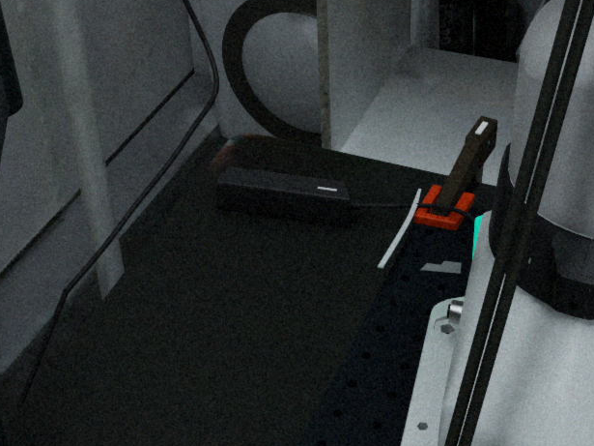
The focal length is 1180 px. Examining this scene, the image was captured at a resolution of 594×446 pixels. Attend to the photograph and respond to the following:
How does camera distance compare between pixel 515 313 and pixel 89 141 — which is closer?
pixel 515 313

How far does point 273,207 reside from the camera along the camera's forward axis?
34.02 inches

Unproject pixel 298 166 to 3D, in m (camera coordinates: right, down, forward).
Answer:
(0.001, -0.044, 0.918)

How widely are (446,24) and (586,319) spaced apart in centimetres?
178.4

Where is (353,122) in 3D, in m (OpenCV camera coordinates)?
(0.072, -0.127, 1.497)

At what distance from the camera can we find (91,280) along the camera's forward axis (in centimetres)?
203.4

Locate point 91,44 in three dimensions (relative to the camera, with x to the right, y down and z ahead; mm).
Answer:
(-375, -324, 2143)

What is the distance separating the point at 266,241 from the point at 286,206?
31mm

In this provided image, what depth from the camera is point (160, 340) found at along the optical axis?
0.778m

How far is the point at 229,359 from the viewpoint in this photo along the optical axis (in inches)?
30.04

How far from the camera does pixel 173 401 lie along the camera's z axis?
2.418ft

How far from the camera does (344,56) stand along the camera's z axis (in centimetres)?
140.5

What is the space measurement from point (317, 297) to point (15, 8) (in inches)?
49.82

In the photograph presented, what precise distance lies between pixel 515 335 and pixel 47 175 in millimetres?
1643

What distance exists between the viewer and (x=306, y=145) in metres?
0.939

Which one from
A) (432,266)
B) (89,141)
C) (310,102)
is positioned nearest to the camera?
(432,266)

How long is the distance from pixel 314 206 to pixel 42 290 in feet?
4.104

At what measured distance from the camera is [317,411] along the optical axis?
2.329ft

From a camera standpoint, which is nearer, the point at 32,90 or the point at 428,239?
the point at 428,239

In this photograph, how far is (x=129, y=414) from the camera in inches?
28.73

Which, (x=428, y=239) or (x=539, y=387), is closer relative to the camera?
(x=539, y=387)

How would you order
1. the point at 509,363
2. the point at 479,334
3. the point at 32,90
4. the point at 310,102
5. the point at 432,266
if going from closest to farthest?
the point at 479,334, the point at 509,363, the point at 432,266, the point at 32,90, the point at 310,102

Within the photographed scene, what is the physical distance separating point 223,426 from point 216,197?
224 millimetres
